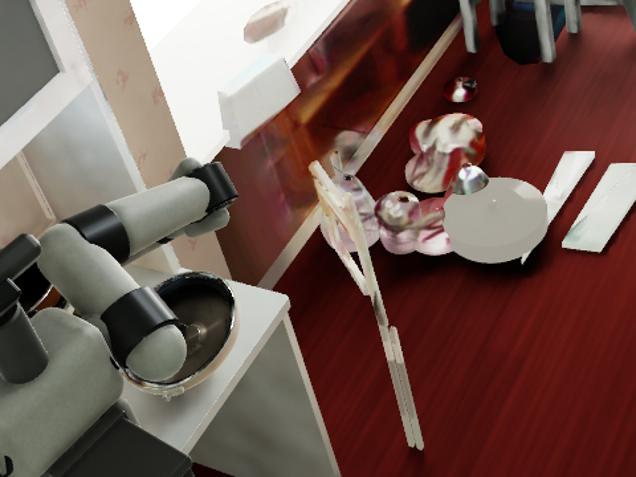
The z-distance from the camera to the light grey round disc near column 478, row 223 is three hundred nineteen centimetres.
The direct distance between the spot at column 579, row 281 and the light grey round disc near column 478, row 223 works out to thirty-four centimetres.
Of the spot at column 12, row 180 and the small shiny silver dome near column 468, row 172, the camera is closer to the spot at column 12, row 180.
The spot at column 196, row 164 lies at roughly one hundred sixty centimetres from the camera.
